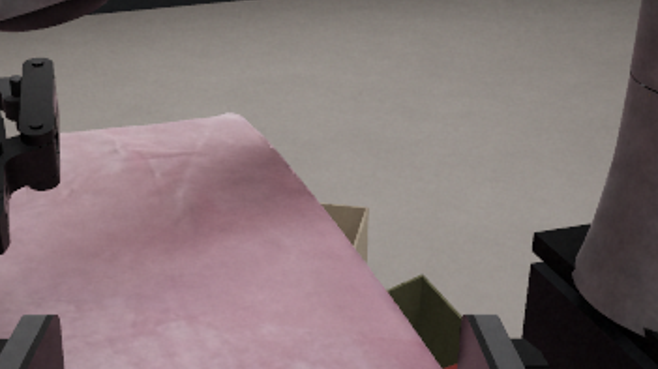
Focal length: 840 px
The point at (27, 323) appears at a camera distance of 0.168 meters.
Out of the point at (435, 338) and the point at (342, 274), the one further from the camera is the point at (435, 338).
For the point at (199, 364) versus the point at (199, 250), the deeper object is the point at (199, 250).
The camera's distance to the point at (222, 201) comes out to 0.677 meters.
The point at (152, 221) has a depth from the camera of 0.643 meters.
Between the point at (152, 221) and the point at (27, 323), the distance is 0.481 meters.
